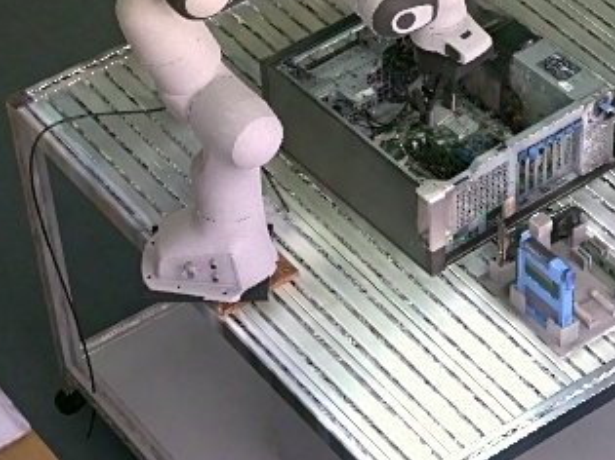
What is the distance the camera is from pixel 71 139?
156.86 inches

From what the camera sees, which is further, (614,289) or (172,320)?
(172,320)

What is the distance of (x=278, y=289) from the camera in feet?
12.083

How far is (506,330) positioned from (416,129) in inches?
19.09

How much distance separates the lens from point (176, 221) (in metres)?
3.652

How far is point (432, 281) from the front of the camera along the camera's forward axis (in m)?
3.676

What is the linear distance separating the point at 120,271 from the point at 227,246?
1357 mm

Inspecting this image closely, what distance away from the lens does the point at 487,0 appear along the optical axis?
12.940 ft

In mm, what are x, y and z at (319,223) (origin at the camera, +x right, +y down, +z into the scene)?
(20, -12, 3792)

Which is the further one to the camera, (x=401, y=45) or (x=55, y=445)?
(x=55, y=445)

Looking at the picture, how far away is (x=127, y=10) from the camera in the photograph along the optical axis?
10.623ft

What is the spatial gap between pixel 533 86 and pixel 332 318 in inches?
21.58

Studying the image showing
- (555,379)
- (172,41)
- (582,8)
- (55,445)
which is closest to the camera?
(172,41)

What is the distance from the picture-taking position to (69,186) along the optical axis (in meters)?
5.136

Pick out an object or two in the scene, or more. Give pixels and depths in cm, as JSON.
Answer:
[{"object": "hard drive", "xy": [535, 273], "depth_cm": 351.7}]

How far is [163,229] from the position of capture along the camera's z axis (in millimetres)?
3670

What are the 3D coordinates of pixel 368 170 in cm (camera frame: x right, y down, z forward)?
(9.9, -9.8, 369.3)

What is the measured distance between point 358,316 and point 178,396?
2.920 ft
